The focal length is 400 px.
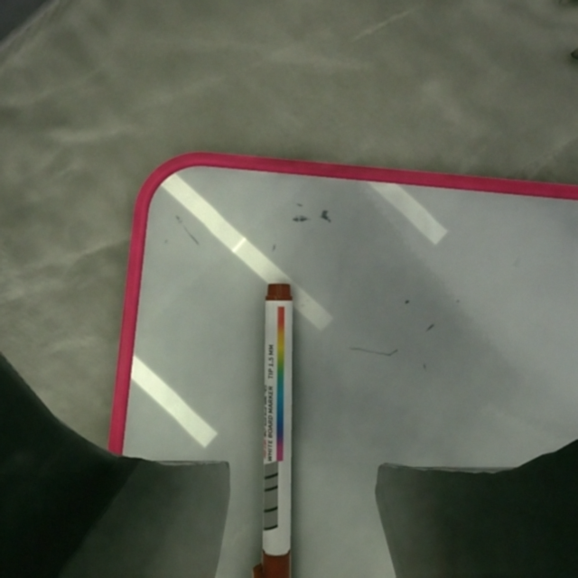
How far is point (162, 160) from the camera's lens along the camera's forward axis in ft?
0.54

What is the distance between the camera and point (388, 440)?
0.15 metres

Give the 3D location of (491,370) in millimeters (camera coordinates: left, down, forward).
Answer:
(-80, 32, 156)

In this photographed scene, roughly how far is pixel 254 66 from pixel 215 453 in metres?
0.16

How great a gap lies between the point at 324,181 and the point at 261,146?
0.102ft

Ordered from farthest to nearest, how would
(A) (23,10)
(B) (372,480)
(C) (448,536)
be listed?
(A) (23,10)
(B) (372,480)
(C) (448,536)

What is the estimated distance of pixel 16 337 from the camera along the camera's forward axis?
0.16m

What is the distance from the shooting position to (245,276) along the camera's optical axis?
0.517ft

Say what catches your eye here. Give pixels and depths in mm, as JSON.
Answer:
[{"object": "white whiteboard marker", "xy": [278, 393], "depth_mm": 145}]

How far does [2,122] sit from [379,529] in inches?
8.90

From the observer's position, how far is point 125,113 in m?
0.17

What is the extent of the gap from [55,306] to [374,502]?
150 millimetres

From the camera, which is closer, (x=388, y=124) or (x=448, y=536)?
(x=448, y=536)

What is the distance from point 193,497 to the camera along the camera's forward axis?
0.07m

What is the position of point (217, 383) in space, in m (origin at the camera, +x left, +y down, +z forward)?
(0.028, 0.037, 0.156)

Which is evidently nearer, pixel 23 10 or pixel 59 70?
pixel 59 70

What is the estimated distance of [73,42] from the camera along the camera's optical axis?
0.550 ft

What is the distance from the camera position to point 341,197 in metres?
0.16
